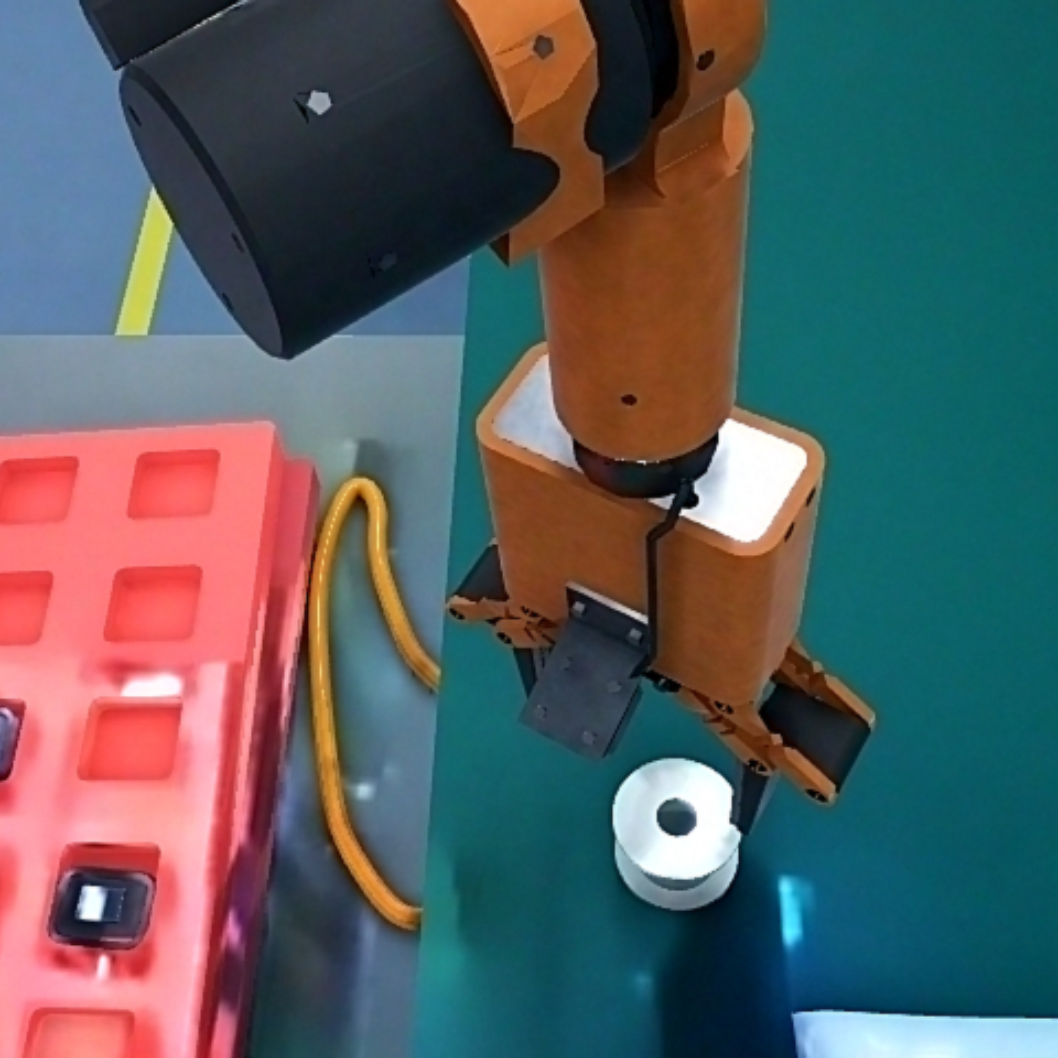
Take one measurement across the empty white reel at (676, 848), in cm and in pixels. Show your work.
True size ≈ 6.3 cm
Edges: (676, 758), (676, 911)
Size in the image = 911 − 758 = 153 px
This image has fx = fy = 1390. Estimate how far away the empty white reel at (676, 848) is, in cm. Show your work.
Distance = focal length × true size / size in the image = 1390 × 6.3 / 153 = 57.2 cm
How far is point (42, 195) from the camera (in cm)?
203.1
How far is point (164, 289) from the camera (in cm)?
188.0
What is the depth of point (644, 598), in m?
0.374
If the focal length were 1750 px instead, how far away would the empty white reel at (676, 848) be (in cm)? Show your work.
Distance = focal length × true size / size in the image = 1750 × 6.3 / 153 = 72.1 cm
